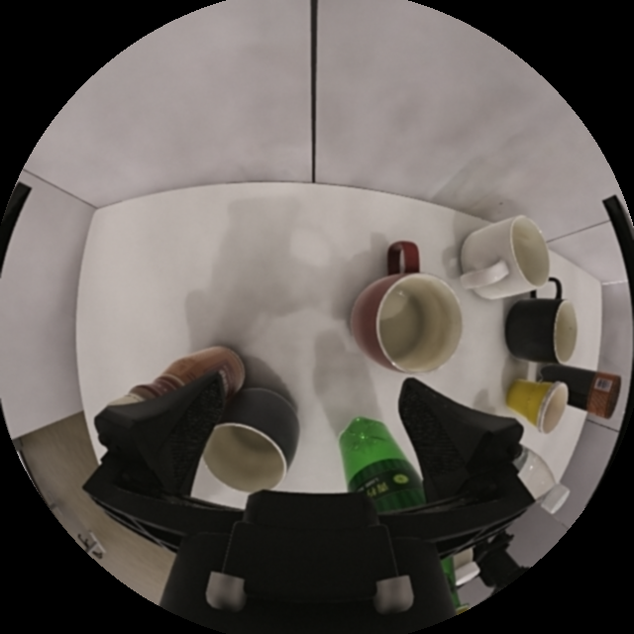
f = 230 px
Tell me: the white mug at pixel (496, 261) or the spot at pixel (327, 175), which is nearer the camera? white mug at pixel (496, 261)
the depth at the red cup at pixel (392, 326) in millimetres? 242
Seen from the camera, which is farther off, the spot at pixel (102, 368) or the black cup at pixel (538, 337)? spot at pixel (102, 368)
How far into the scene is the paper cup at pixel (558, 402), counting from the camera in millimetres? 176
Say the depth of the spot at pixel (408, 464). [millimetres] 143
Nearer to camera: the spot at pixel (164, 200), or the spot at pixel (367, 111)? spot at pixel (367, 111)
